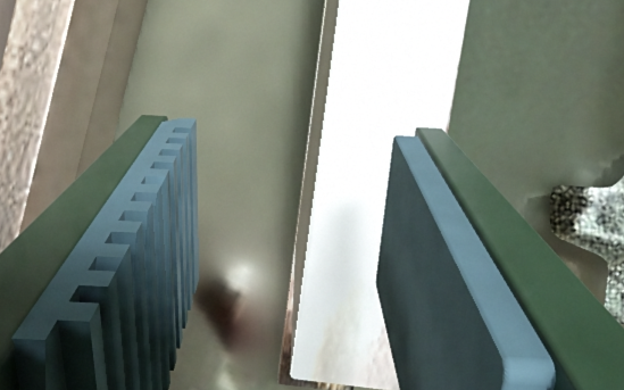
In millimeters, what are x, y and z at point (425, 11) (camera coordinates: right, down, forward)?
(20, -33, 110)

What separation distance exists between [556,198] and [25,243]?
12.6cm

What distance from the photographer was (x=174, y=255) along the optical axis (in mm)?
66

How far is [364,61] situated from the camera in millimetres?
111

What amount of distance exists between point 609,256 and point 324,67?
8.2cm

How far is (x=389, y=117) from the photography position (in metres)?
0.113

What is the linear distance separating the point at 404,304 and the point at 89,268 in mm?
36

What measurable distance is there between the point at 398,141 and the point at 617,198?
0.301 ft

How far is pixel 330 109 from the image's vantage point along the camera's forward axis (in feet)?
0.368

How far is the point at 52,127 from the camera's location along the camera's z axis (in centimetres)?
10.8

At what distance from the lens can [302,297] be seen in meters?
0.118

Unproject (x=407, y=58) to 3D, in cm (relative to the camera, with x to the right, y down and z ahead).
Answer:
(1.7, -2.5, 11.1)

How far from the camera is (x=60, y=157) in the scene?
4.56 inches

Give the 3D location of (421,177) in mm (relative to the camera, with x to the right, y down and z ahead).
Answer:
(11, -2, 64)

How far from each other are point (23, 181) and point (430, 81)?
3.00 inches

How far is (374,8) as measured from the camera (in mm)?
110

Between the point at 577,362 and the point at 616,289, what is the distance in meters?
0.124

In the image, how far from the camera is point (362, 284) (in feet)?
0.387
